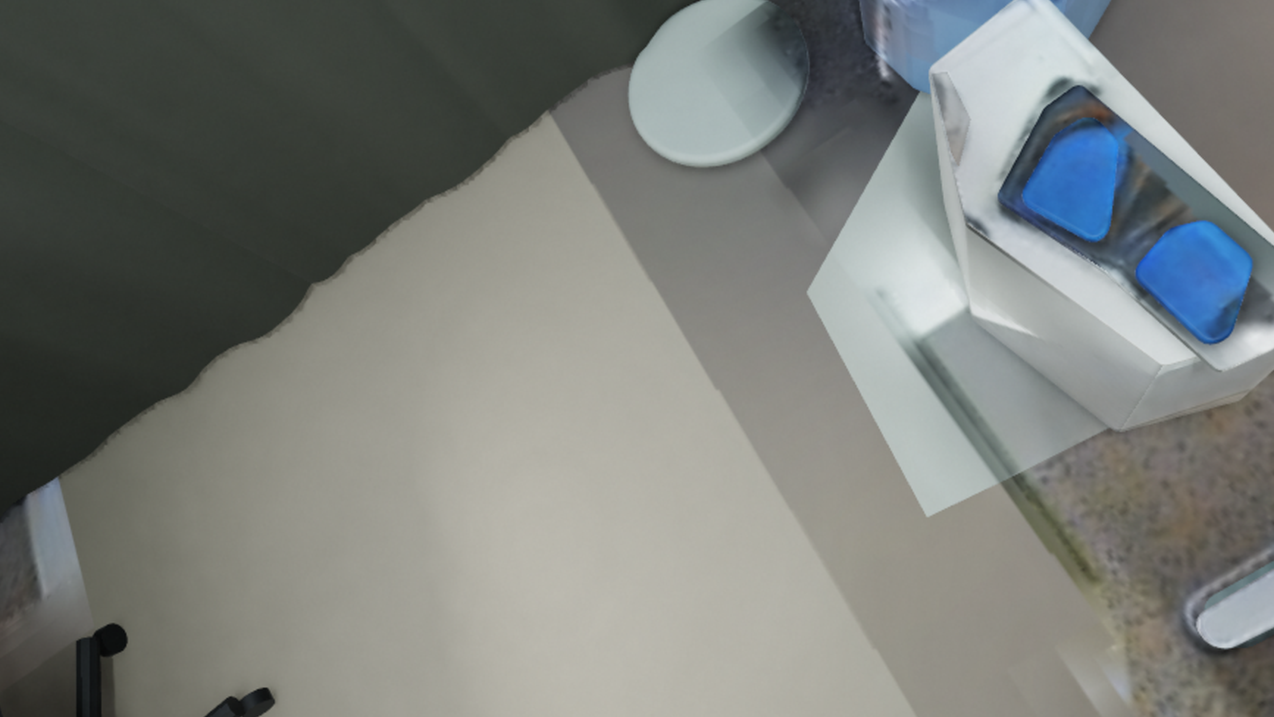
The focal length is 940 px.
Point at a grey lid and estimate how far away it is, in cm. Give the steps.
Location: (691, 75)
Endpoints: (651, 148), (786, 13)
Apparent size = √((786 − 651)² + (148 − 13)²) = 191 px
Physical size ≈ 29.8 cm
Depth = focal length × physical size ÷ apparent size = 940 × 29.8 ÷ 191 = 146.7 cm
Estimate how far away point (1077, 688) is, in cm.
115.9
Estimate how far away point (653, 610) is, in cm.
138.5
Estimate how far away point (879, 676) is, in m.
1.248
